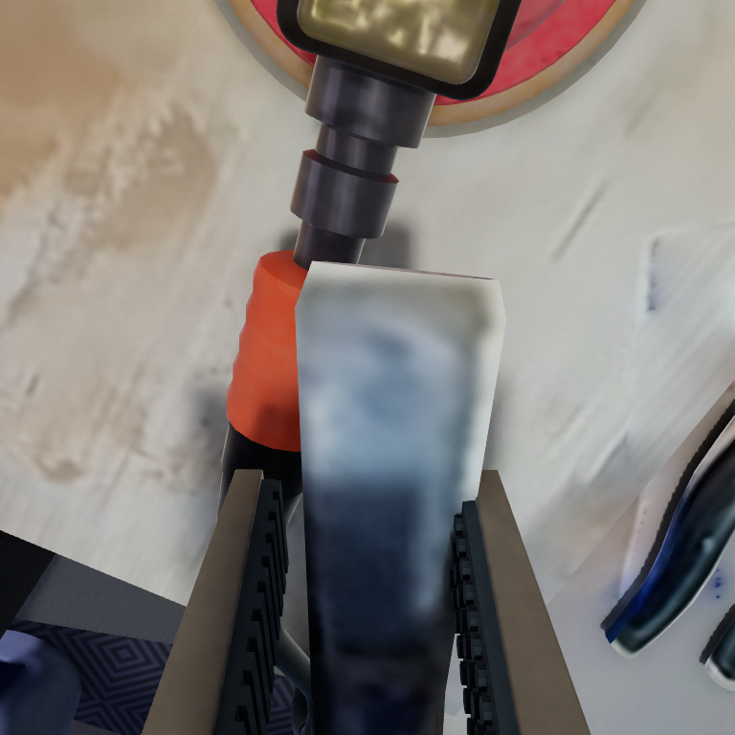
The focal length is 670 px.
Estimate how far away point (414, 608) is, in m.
0.11
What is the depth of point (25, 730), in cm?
115.8
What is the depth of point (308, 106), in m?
0.12
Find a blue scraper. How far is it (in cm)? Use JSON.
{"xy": [431, 365], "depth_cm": 8.9}
